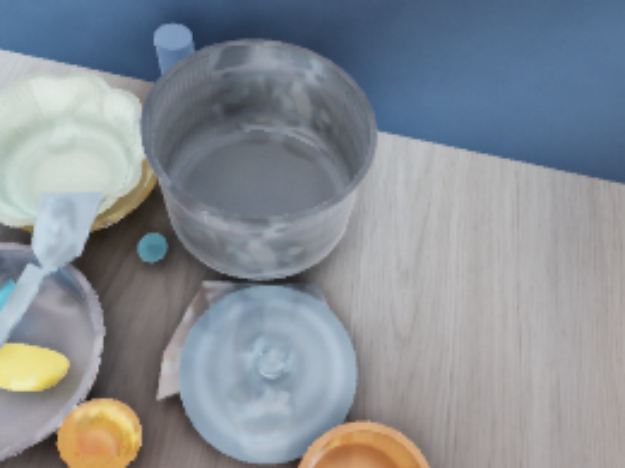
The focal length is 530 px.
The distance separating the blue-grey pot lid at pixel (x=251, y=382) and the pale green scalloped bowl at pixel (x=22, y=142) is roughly 20.4 cm.
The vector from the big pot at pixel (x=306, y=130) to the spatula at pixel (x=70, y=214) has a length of 15.4 cm.
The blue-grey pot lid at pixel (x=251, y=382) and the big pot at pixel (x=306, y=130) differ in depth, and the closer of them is the blue-grey pot lid.
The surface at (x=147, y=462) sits 25.7 cm from the camera.
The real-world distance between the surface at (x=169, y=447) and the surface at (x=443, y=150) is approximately 26.0 cm.
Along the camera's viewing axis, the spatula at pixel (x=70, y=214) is 27.3 cm out.
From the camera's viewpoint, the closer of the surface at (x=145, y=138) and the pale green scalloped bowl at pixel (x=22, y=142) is the surface at (x=145, y=138).
